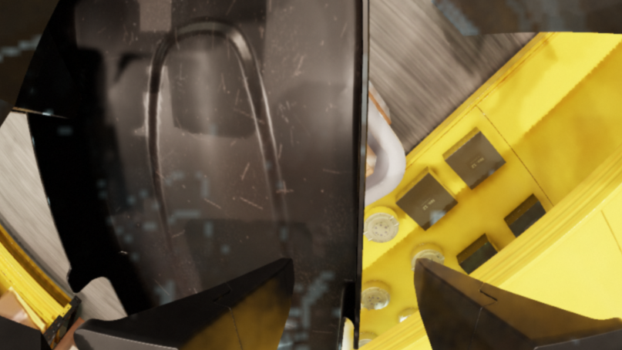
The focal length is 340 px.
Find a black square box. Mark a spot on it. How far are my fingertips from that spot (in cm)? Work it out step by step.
Where the fingertips would meet: at (354, 267), depth ≈ 12.3 cm
Black square box: at (420, 199), depth ≈ 84.1 cm
Ahead = object depth - fingertip depth = 84.1 - 12.3 = 71.8 cm
Right of the fingertips ≈ 17.2 cm
Down from the fingertips ≈ -3.6 cm
Straight-line distance = √(ahead² + right² + down²) = √(71.8² + 17.2² + (-3.6)²) = 73.9 cm
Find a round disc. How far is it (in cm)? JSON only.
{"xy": [380, 291], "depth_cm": 98.7}
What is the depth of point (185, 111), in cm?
12.9
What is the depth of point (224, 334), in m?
0.065
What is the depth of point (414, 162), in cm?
84.4
